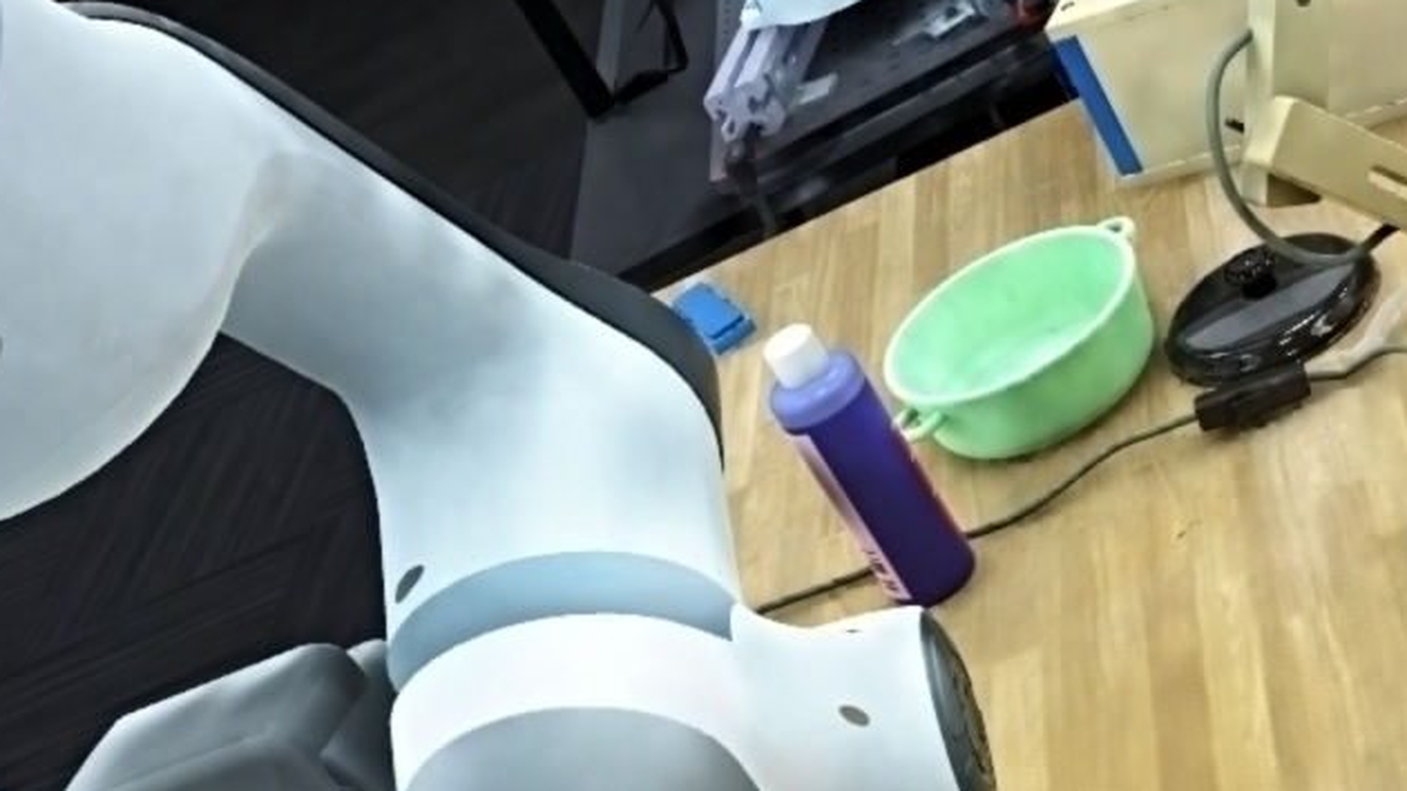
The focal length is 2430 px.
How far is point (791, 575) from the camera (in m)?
1.35
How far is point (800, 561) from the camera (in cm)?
135.8
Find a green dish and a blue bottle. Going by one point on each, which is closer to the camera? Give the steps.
Green dish: pixel (1077, 293), depth ≈ 140.8 cm
Blue bottle: pixel (869, 492), depth ≈ 121.4 cm
Comparison: 121.4 < 140.8
Closer: blue bottle
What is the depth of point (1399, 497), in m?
1.14
